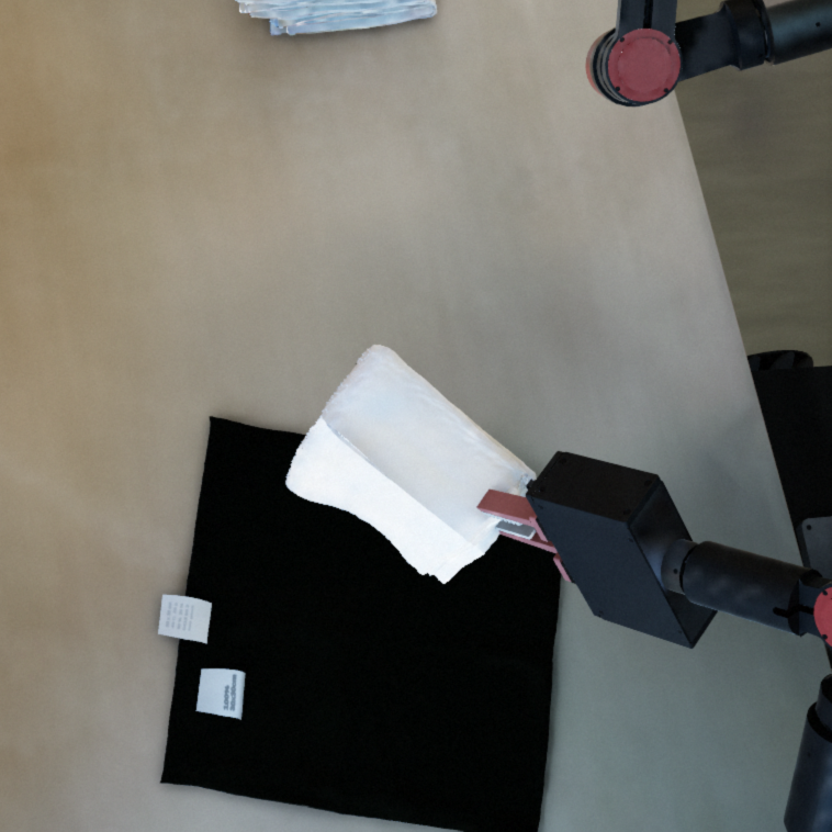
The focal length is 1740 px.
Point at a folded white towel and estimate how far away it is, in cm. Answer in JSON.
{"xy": [411, 445], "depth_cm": 130.7}
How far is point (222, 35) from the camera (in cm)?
163.0
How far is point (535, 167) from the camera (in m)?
1.64
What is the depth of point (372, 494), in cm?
132.2
